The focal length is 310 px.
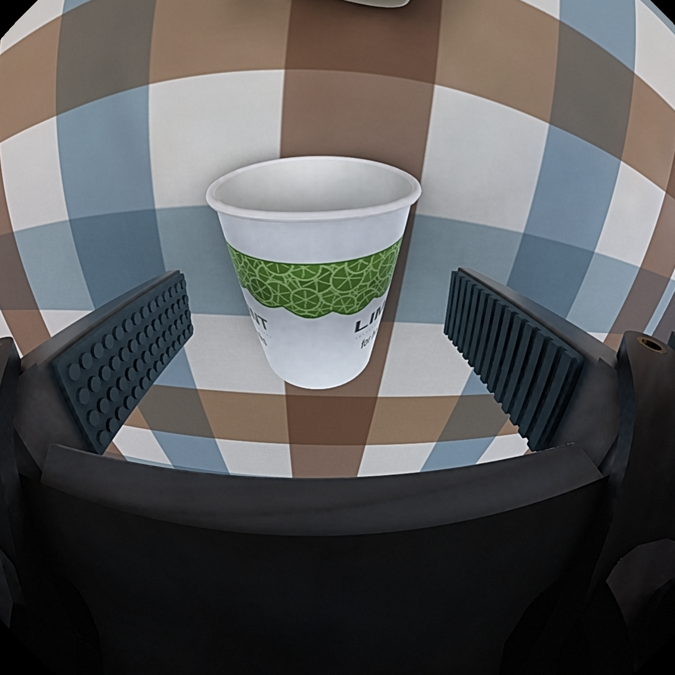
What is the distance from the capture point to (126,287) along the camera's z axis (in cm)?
15.2

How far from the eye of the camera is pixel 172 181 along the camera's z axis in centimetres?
12.0

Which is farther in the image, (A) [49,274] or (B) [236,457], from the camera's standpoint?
(B) [236,457]

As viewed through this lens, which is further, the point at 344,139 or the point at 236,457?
the point at 236,457

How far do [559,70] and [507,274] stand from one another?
0.121 metres

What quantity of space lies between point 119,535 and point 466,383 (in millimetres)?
225

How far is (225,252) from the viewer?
145mm

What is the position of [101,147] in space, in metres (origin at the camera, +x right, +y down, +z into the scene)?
(-0.119, -0.093, 0.102)

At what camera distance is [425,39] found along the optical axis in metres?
0.084

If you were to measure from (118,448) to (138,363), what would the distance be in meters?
0.300

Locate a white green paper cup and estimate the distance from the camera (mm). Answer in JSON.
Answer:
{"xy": [309, 303], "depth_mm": 93}

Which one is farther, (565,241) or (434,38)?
(565,241)

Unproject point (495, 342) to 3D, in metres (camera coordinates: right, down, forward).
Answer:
(0.038, 0.001, 0.068)

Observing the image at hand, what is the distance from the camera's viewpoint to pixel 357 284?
92 millimetres

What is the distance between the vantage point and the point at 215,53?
0.085m

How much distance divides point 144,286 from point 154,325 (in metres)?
0.012

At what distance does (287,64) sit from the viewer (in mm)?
92

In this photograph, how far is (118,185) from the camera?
0.382 ft
